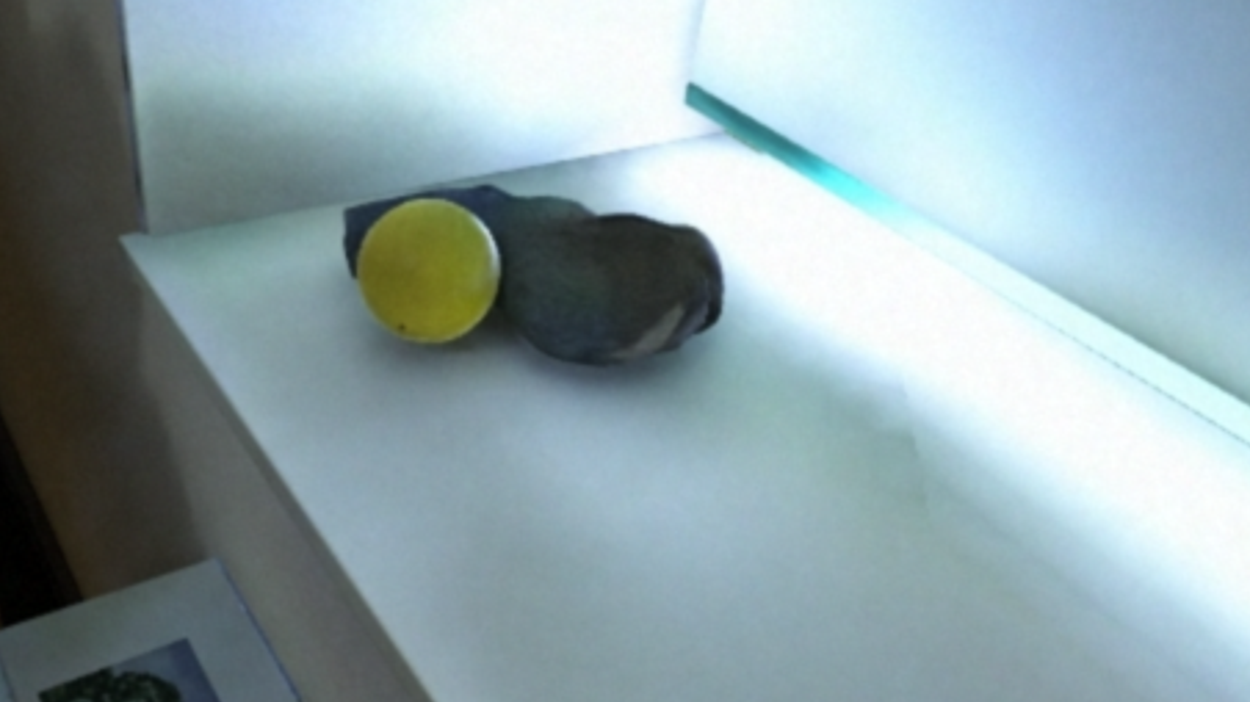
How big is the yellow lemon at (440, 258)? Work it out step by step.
Actual span ≈ 6.7 cm
Edges: (378, 320), (478, 221)
Span in the image = √((478 − 378)² + (320 − 221)²) = 141 px
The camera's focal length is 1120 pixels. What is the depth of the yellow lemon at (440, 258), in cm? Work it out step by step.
Distance = focal length × actual span / span in the image = 1120 × 6.7 / 141 = 53.2 cm
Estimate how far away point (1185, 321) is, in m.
0.513
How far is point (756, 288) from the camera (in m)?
0.642
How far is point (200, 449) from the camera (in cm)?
61.8
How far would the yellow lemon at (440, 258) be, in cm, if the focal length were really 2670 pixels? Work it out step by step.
Distance = focal length × actual span / span in the image = 2670 × 6.7 / 141 = 126.9 cm
